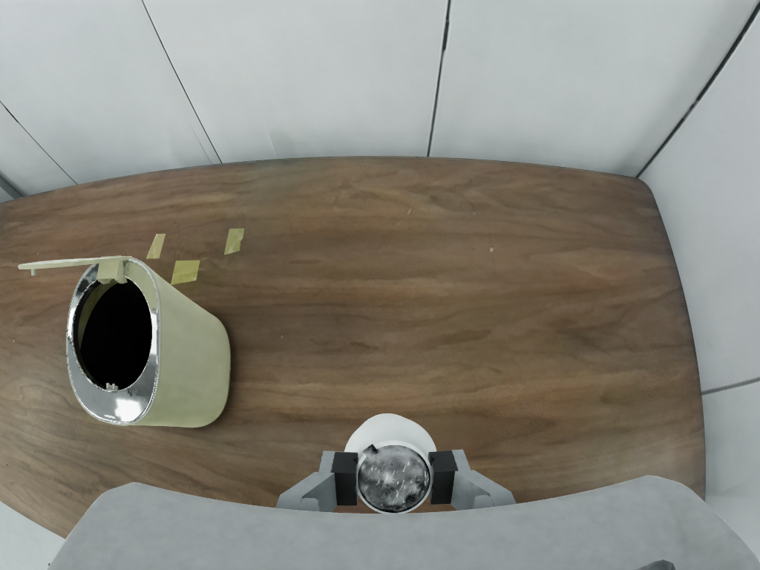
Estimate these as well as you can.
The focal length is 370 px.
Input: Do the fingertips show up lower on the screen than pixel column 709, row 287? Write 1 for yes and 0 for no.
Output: 1
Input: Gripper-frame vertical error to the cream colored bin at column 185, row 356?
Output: down: 1.3 cm
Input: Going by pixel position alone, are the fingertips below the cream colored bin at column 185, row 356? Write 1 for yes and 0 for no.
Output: 1
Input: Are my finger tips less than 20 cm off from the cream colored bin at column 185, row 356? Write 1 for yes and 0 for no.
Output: 0
